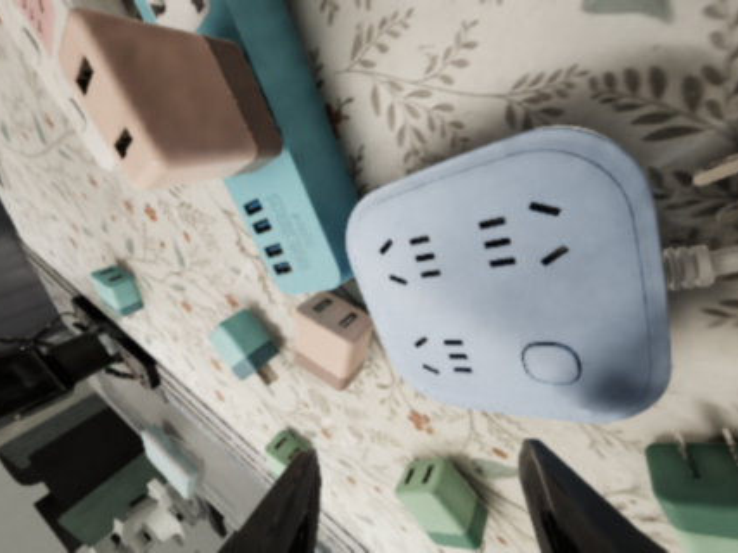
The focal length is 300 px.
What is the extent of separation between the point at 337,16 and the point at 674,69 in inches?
4.43

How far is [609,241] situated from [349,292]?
0.13m

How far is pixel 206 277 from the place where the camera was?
0.880ft

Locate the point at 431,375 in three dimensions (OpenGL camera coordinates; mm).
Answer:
(28, -43, -125)

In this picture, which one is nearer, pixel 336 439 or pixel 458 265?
pixel 458 265

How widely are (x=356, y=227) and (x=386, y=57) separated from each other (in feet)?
0.21

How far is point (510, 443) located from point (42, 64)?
35.3 centimetres

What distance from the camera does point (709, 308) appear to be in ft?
0.29

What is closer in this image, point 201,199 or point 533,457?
point 533,457

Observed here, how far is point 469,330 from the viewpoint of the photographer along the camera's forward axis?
0.10m

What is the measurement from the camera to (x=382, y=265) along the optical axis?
11.5 cm

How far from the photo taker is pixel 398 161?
127 millimetres

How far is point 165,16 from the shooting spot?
0.403ft

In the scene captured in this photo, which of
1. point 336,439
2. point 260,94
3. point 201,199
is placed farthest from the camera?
point 336,439

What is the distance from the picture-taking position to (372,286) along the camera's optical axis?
12.2cm

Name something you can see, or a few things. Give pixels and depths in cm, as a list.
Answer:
- blue square power strip (566, 223): 7.5 cm
- pink plug (329, 356): 16.8 cm
- teal plug (251, 356): 23.0 cm

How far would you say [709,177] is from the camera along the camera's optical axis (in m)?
0.07

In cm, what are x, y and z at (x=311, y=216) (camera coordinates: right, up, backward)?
(-2.3, 2.5, -12.5)
